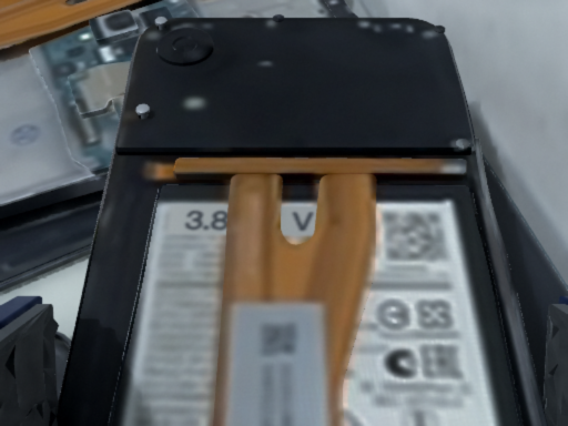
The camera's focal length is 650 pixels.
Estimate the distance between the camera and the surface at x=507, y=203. 16.5 cm.
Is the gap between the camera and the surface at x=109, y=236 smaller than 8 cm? No.
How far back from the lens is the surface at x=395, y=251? 11.3 cm.
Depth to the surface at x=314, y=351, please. 10.1 cm.
